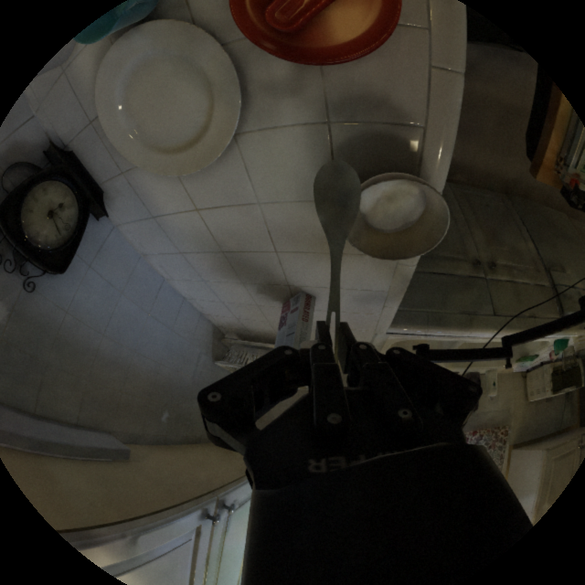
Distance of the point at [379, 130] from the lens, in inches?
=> approximately 8 in
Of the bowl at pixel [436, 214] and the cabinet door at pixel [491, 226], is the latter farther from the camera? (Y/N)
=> Y
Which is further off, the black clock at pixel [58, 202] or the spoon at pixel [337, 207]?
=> the black clock
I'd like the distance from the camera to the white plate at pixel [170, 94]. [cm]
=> approximately 17 cm
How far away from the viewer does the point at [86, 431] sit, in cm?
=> approximately 29 cm
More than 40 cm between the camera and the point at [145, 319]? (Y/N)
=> Y
